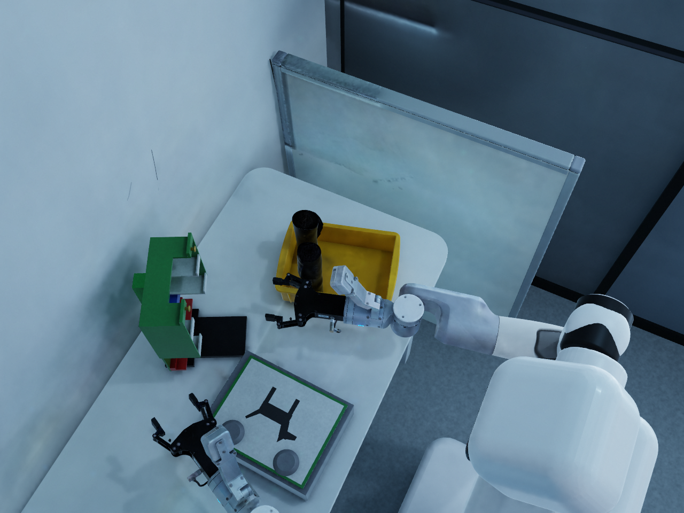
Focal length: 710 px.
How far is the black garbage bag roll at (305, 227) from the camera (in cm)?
142.0
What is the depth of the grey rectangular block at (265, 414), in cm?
138.9
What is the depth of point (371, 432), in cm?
214.7
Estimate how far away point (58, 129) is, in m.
1.026
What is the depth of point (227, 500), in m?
1.171
